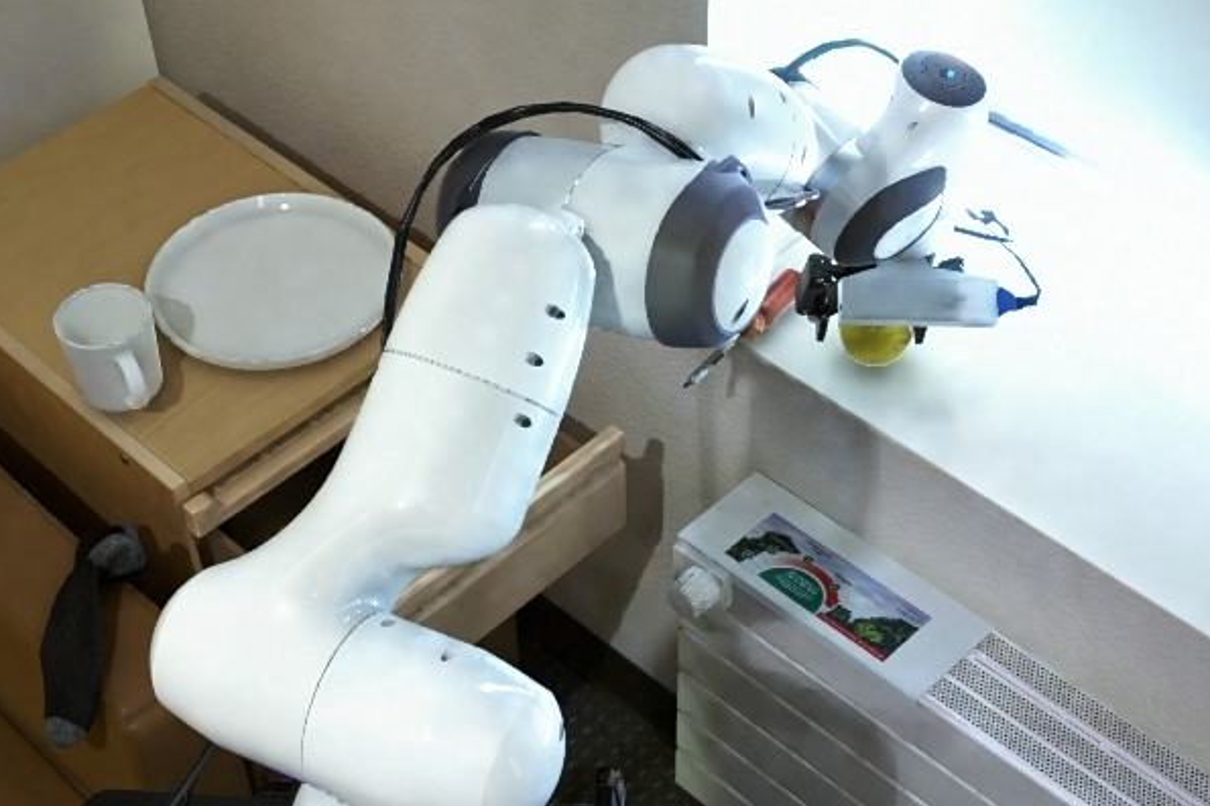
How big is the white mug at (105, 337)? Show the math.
Real size ≈ 12.3 cm
Opposite edges: (95, 284), (120, 410)
Size in the image = √((120 − 95)² + (410 − 284)²) = 128 px
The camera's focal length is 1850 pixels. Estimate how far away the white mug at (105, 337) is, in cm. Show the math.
Depth = focal length × real size ÷ size in the image = 1850 × 12.3 ÷ 128 = 177.8 cm
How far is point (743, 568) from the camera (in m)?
1.818
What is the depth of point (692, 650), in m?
1.968
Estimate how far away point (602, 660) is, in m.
2.422
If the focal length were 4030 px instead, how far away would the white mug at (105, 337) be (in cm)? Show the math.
Depth = focal length × real size ÷ size in the image = 4030 × 12.3 ÷ 128 = 387.3 cm
